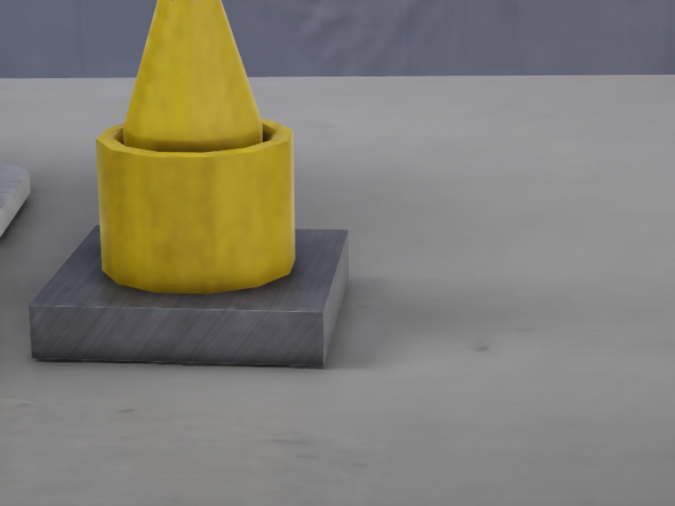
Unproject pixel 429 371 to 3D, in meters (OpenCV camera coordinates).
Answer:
(0.019, 0.024, 0.351)

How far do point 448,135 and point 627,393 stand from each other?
9.23 inches

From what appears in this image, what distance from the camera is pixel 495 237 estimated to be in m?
0.446

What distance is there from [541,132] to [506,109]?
0.038 meters

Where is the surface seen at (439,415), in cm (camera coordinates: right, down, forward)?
(2.0, 3.1, 32.8)

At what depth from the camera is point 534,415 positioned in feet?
1.075

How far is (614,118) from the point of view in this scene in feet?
1.924

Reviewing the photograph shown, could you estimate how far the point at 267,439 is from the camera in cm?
31.7

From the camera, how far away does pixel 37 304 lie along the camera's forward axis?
35.5cm

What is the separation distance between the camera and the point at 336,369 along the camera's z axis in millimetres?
352

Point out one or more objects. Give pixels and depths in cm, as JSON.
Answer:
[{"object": "holder", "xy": [199, 249], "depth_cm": 35.8}]

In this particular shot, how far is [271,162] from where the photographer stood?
1.189 feet

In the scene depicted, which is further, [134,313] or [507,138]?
[507,138]

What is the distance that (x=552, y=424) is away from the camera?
0.323m

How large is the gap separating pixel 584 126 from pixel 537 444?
276mm

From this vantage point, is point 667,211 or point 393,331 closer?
point 393,331

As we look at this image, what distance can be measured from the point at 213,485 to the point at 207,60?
0.103 meters

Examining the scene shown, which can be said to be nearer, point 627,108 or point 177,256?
point 177,256
